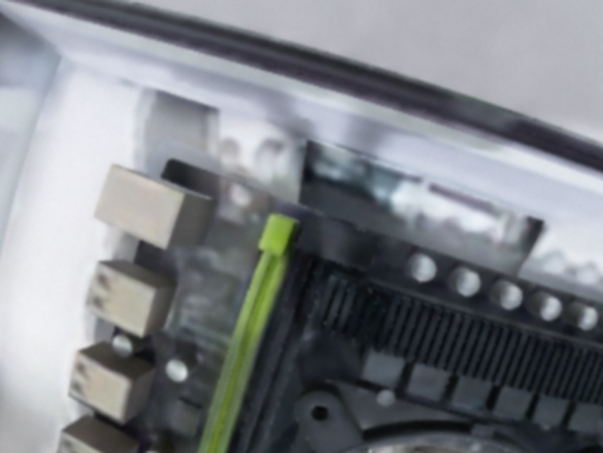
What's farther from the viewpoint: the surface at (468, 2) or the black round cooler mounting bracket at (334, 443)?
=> The black round cooler mounting bracket at (334, 443)
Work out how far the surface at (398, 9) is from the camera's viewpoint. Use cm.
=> 7.1 centimetres
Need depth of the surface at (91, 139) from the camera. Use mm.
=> 134 millimetres
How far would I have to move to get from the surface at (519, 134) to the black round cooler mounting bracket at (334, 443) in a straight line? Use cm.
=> 8.2 centimetres
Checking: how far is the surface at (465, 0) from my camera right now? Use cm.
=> 6.6 centimetres
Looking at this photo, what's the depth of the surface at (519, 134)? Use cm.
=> 8.6 centimetres
